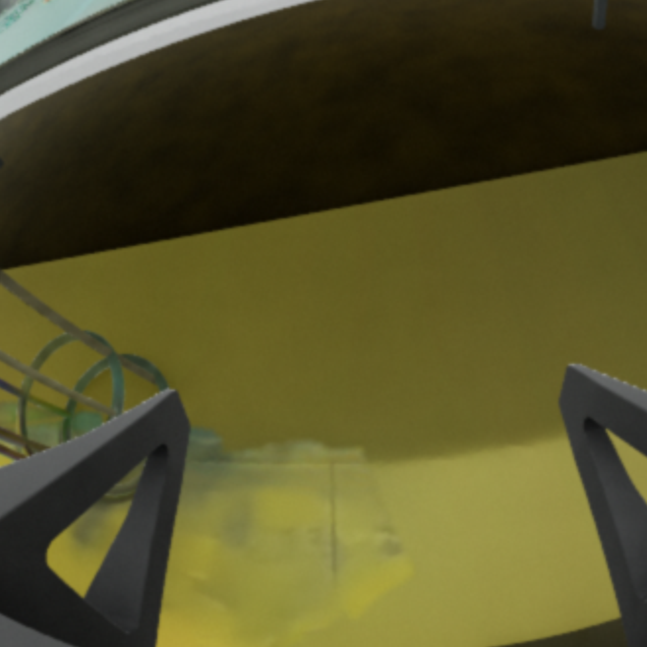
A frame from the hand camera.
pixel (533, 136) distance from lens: 106.3 cm
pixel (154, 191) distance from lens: 141.6 cm
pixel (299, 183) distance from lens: 123.4 cm
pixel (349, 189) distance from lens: 117.2 cm
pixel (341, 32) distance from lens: 155.8 cm
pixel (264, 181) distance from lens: 127.9 cm
